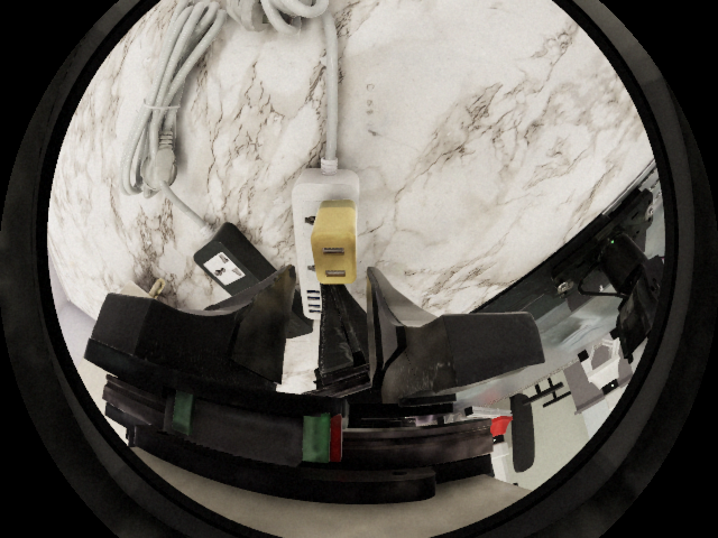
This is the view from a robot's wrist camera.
Looking at this photo, what's the depth of the black power strip located at (217,261)? Tell me briefly.
Approximately 0.211 meters.
Which is the far one, the point at (160,280) or the point at (443,47)? Tell me briefly.
The more distant is the point at (160,280).
For my depth test, please say which of the yellow plug located at (338,226) and the point at (255,356) is the farther object. Tell me briefly.
The more distant is the yellow plug located at (338,226).
Check whether the distance from the camera to the point at (386,259) is below 0.2 meters. Reply YES or NO.
NO
Give the depth of the point at (344,254) relative to the camera. Tell me briefly.
Somewhere near 0.146 meters.
Using depth, how far is the yellow plug located at (338,226) from the black power strip located at (217,261)? Tell me briefly.
They're about 0.142 meters apart.
How far is the point at (359,248) from where the picture was taken? Tell me briefly.
Roughly 0.241 meters.
Can you tell how far the point at (246,129) is from the camera? Tell me briefly.
Roughly 0.159 meters.
